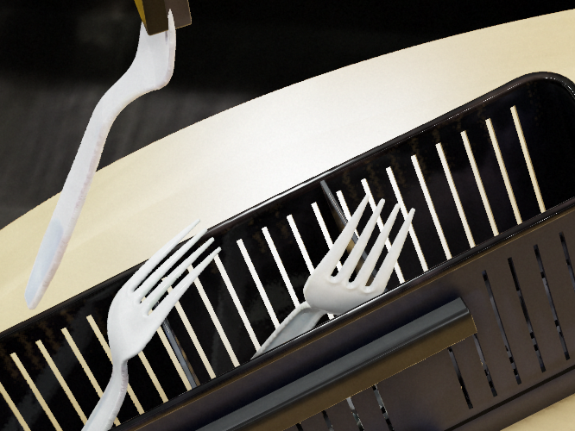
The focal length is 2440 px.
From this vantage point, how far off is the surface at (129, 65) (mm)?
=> Approximately 1805 millimeters.
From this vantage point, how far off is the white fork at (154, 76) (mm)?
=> Approximately 734 millimeters.
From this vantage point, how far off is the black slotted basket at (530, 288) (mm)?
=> Approximately 857 millimeters.
